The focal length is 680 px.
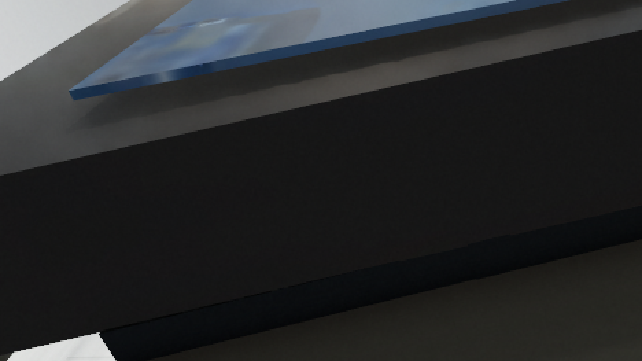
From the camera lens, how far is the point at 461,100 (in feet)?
0.546

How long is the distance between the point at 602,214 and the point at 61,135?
14.7 centimetres

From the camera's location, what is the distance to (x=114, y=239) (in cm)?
19.5

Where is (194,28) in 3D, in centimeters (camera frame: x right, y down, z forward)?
(-3.7, -4.6, 21.3)

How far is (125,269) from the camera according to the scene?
0.200m

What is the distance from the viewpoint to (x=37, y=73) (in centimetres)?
24.5

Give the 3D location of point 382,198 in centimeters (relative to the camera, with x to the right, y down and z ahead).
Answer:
(1.6, 0.5, 18.4)

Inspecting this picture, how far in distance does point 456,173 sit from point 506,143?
0.62 inches

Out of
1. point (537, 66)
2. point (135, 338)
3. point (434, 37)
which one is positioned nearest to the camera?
point (537, 66)

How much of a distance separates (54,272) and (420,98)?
0.353 ft

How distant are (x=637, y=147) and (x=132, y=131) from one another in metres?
0.131

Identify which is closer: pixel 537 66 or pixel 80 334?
pixel 537 66

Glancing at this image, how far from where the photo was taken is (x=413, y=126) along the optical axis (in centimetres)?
17.1

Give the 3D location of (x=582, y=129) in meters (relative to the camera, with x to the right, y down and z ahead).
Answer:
(0.068, -0.013, 0.169)

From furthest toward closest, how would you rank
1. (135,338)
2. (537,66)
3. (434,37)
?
(135,338) → (434,37) → (537,66)

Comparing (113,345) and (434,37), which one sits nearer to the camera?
(434,37)

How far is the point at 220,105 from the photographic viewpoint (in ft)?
0.605

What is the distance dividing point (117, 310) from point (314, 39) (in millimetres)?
93

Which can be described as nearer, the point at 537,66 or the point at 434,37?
the point at 537,66

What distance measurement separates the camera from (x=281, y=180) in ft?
0.597

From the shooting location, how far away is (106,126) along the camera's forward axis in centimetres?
19.2

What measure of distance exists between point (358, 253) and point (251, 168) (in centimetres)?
3.9

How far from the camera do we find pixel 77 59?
246 millimetres
